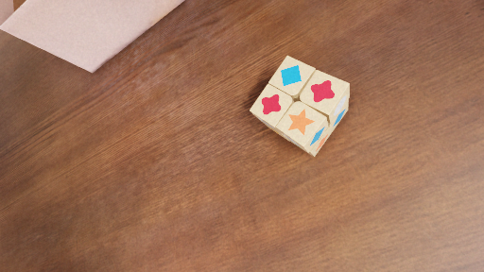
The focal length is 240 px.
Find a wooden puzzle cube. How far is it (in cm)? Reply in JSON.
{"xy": [308, 106], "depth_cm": 15.9}
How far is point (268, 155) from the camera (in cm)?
21.4
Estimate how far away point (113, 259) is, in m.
0.255
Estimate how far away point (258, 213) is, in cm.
20.6
